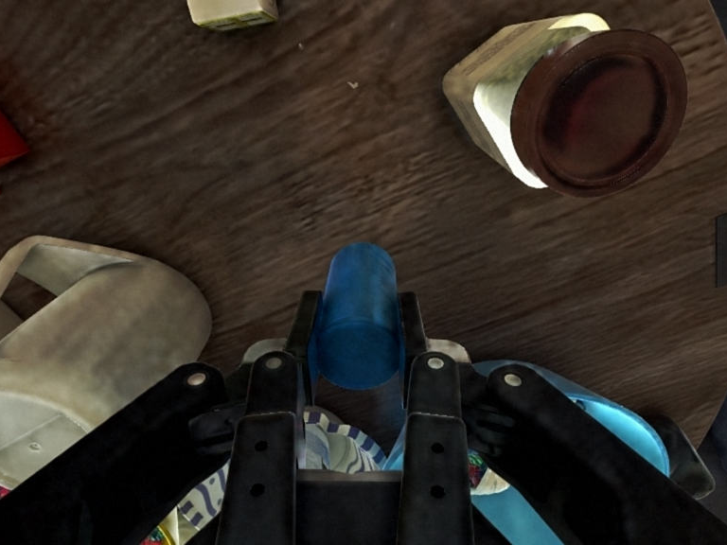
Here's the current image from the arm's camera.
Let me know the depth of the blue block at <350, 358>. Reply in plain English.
13.3 cm from the camera.
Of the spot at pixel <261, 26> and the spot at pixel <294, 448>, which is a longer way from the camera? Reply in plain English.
Farther: the spot at pixel <261, 26>
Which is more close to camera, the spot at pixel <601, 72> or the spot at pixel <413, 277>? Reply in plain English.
I'd say the spot at pixel <601, 72>.
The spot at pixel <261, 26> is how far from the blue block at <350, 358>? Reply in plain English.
My estimate is 16.0 cm.
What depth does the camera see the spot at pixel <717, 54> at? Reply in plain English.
Close to 19.7 cm.
